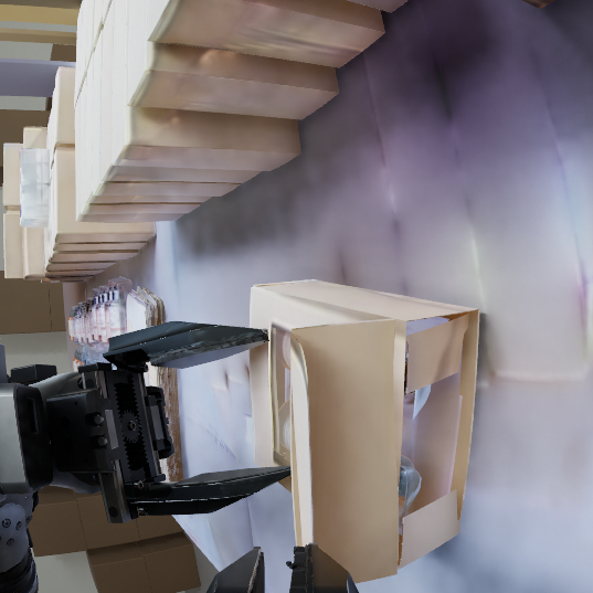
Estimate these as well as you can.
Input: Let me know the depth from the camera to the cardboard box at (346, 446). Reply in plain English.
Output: The depth is 14.6 centimetres.
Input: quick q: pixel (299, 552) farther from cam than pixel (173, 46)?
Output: no
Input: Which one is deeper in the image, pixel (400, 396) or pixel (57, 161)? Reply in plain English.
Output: Pixel (57, 161) is the farther one.
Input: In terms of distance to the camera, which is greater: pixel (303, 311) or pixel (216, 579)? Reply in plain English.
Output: My answer is pixel (303, 311).
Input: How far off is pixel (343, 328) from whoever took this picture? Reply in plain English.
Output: Pixel (343, 328) sits about 14.1 centimetres away.
